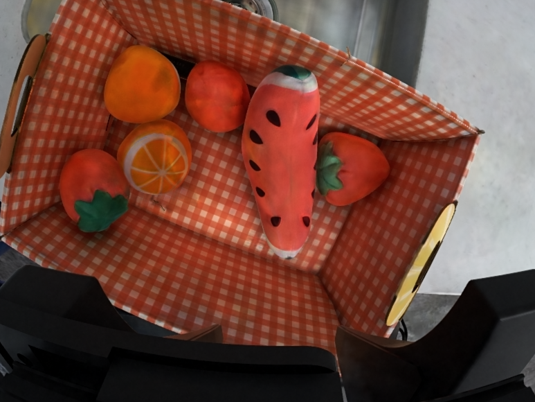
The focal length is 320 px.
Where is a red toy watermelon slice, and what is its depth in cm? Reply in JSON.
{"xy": [275, 141], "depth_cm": 19.3}
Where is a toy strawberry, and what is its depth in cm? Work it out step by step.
Location: (347, 182)
Opposite edges: (351, 203), (354, 135)
Apparent size = √((354 − 351)² + (203 − 135)²) = 68 px
Real size ≈ 5.0 cm
Depth = focal length × real size / apparent size = 320 × 5.0 / 68 = 23.5 cm
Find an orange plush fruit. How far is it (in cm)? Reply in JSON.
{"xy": [141, 75], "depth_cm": 18.5}
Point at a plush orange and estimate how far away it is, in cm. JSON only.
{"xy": [160, 159], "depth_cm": 19.9}
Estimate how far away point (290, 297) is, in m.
0.226
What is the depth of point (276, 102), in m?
0.179
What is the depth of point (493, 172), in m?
0.280
